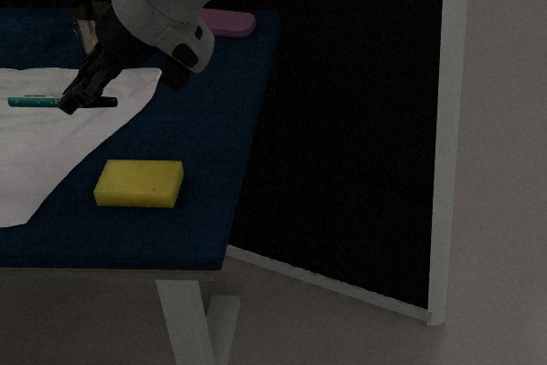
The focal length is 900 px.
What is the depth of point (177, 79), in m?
1.052
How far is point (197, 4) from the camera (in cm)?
100.4
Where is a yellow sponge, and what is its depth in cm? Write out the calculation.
Pixel: (154, 176)
Edge pixels: (98, 182), (180, 184)
Size in the image = sqrt((180 - 98)^2 + (184 - 182)^2) = 82 px
Real size: about 10.7 cm
Depth = focal length * real size / size in the image = 900 * 10.7 / 82 = 117.4 cm
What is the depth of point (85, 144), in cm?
128.1
